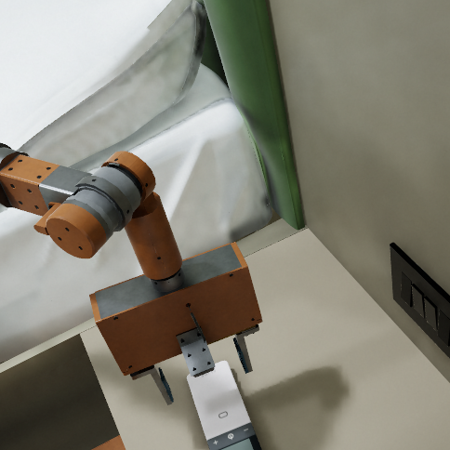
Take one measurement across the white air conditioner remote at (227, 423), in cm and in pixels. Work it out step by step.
Real size ≈ 5.4 cm
Endpoints: (204, 432), (248, 415)
Size in pixels = √((248 − 204)² + (432 − 415)²) = 47 px
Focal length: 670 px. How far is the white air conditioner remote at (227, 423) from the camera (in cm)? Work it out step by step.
Distance = focal length × real size / size in pixels = 670 × 5.4 / 47 = 77.0 cm
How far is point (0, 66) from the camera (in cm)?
97.1
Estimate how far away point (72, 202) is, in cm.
53.4
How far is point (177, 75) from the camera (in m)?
0.949
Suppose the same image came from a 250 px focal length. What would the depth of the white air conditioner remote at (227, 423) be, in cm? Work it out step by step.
Distance = focal length × real size / size in pixels = 250 × 5.4 / 47 = 28.7 cm
